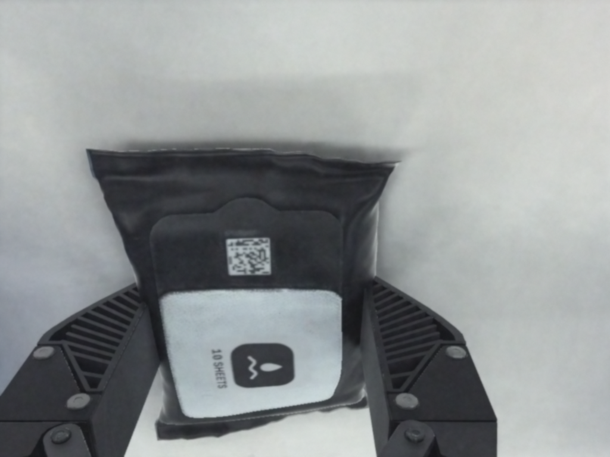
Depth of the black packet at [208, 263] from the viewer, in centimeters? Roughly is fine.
17cm
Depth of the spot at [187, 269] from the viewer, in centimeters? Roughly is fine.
17cm
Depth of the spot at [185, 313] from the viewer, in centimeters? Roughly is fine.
17cm
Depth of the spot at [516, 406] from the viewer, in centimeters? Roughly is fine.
24cm
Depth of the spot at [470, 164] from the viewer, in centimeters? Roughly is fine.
18cm
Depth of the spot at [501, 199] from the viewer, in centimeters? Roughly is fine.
18cm
